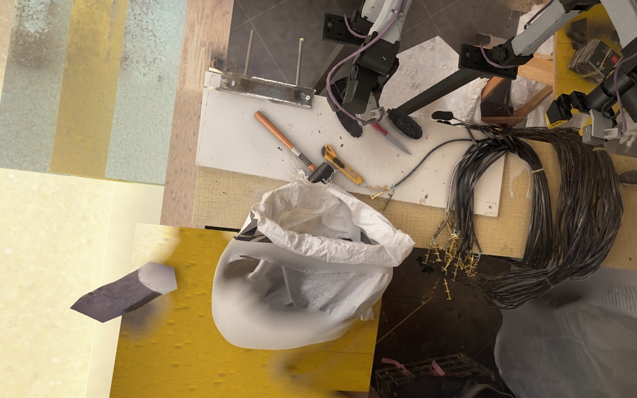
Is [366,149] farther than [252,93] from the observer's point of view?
Yes

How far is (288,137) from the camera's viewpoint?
120.7cm

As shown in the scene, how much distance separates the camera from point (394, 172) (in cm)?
127.7

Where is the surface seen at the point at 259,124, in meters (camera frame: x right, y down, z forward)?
(-0.169, -0.213, 1.190)

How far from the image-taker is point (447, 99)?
2.251 metres

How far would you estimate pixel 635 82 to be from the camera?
89.0cm

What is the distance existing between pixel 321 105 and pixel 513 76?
667 millimetres

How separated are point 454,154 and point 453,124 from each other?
162 millimetres

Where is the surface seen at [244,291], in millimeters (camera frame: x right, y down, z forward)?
(-186, 234, 1049)

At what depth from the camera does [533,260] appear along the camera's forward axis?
4.487ft

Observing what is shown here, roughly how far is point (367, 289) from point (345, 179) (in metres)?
0.334

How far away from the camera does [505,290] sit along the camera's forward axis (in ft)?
5.241

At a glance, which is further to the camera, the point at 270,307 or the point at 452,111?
the point at 452,111

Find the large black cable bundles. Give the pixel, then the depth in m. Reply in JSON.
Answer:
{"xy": [573, 168], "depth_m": 1.406}

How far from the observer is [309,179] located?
1.182 meters

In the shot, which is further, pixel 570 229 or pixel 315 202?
pixel 570 229

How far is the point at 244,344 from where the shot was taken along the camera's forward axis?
1.146 metres

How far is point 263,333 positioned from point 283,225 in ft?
0.940
